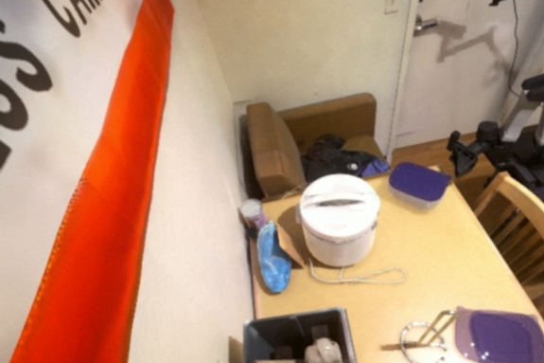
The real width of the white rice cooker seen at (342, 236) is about 0.263 m.
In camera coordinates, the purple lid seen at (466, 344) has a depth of 0.892 m.
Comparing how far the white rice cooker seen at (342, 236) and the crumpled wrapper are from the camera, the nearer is the crumpled wrapper.
